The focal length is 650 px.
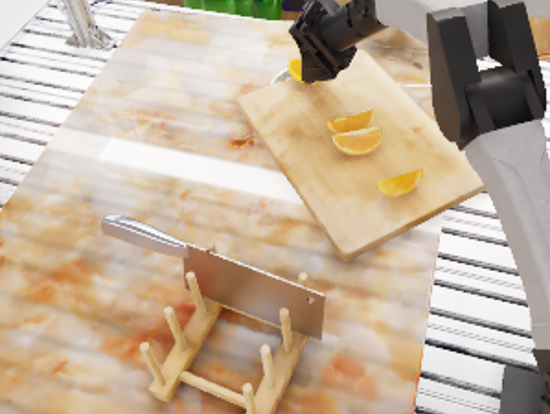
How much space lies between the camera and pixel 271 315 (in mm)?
774

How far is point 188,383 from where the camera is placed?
0.757 metres

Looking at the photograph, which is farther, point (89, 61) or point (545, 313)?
point (89, 61)

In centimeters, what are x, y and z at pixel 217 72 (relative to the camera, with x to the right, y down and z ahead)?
(-9.5, -22.8, 108.4)

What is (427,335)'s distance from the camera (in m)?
0.775

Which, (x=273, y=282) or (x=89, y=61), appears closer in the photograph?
(x=273, y=282)

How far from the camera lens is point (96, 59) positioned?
114.5 centimetres

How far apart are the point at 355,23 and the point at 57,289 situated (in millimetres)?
521

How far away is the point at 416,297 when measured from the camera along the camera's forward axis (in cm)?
80.5

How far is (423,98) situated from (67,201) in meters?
0.557

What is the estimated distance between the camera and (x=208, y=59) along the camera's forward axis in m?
1.106

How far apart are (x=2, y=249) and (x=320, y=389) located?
46.5 cm

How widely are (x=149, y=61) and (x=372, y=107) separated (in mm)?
402

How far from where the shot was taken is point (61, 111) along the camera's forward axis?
1058 mm

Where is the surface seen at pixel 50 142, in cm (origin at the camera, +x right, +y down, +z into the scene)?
(-34.4, -10.2, 101.6)

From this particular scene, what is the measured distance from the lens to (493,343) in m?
0.765

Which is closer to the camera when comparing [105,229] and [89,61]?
[105,229]
